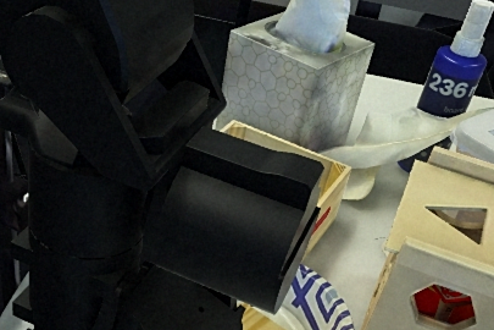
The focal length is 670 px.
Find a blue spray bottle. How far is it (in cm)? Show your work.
Pixel: (461, 77)
Edge pixels: (439, 117), (462, 56)
Apparent size = √((462 - 439)² + (117 - 56)²) = 65 px
Real size ≈ 6.5 cm
Distance = focal length · real size / apparent size = 670 · 6.5 / 65 = 67.0 cm
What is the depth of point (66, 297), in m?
0.324
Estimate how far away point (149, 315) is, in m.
0.326
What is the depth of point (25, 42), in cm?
23.9
